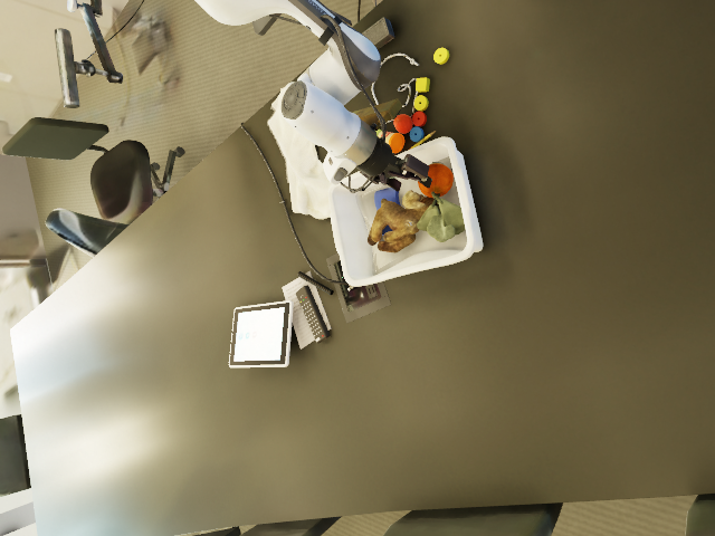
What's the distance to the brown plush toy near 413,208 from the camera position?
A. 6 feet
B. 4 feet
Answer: B. 4 feet
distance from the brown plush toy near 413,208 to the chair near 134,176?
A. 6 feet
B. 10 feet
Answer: A. 6 feet
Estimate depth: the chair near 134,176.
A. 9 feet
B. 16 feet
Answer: A. 9 feet
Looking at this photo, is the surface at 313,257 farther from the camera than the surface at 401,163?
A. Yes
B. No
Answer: A. Yes
